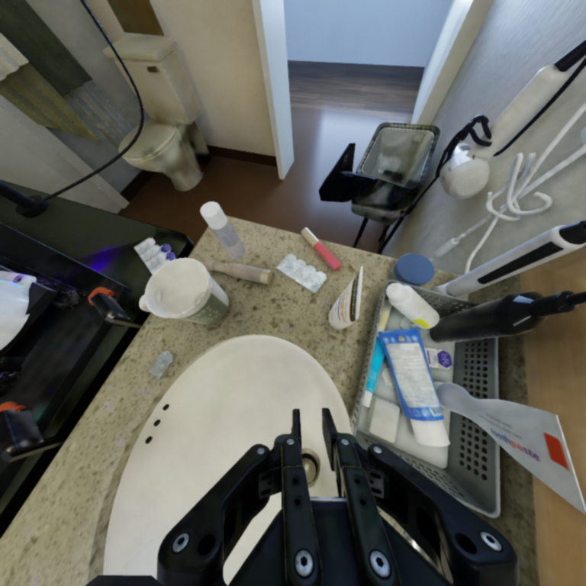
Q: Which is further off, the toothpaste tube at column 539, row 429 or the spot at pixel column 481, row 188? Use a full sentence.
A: Comparing the toothpaste tube at column 539, row 429 with the spot at pixel column 481, row 188, the object at greater depth is the spot at pixel column 481, row 188.
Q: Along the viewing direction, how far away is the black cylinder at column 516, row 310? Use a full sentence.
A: From the viewpoint of this photo, the black cylinder at column 516, row 310 is 175 mm away.
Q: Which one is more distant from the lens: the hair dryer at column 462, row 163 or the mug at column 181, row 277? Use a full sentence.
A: Out of the hair dryer at column 462, row 163 and the mug at column 181, row 277, the one further from the camera is the hair dryer.
